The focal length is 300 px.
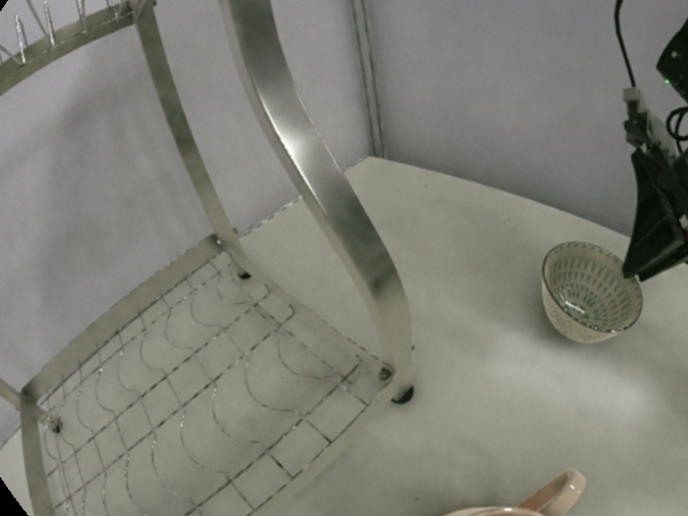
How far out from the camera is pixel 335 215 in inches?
5.06

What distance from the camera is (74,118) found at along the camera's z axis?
23.2 centimetres

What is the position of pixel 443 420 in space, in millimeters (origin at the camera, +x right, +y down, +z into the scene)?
(82, 139, 215)

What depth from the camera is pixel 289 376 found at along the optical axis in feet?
0.896

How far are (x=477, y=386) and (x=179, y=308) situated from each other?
1.229 ft

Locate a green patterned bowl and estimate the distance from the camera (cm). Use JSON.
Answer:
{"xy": [599, 305], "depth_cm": 23.3}

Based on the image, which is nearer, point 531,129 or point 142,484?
point 142,484

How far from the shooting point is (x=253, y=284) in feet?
1.238

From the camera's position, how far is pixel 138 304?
299 millimetres

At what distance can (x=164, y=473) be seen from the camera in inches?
7.82

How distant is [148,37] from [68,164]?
203mm

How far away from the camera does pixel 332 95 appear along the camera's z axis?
1.724 feet

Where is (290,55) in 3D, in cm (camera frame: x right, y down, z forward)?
(-9.8, -34.8, 42.2)

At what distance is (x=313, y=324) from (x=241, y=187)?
321 millimetres

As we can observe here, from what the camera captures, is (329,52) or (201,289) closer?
(201,289)

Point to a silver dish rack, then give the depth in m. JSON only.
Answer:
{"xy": [340, 213], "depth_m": 0.130}

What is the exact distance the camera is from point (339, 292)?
344 millimetres

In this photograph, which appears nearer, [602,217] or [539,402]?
[539,402]

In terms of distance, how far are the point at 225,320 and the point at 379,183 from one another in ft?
1.136
